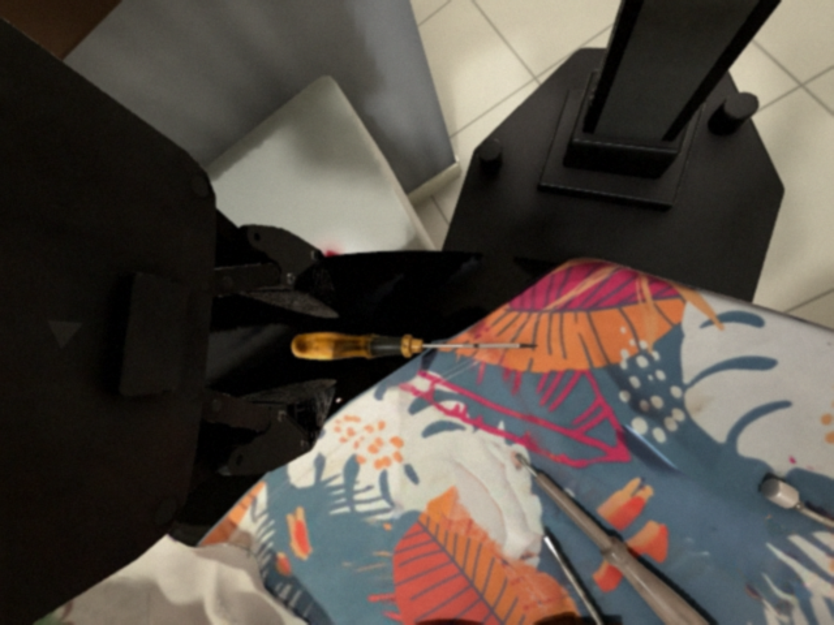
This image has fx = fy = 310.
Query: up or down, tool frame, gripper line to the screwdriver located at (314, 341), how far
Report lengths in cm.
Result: up 0.5 centimetres
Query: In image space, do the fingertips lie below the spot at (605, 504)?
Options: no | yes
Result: no
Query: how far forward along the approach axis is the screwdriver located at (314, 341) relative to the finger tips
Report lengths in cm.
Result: 1.6 centimetres
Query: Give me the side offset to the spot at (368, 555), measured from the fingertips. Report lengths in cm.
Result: right 1.8 centimetres
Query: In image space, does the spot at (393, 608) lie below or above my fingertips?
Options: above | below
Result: below
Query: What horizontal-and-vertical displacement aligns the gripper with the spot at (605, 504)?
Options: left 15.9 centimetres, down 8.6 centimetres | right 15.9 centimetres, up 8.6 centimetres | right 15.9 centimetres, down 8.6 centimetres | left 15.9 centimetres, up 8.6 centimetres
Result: right 15.9 centimetres, down 8.6 centimetres
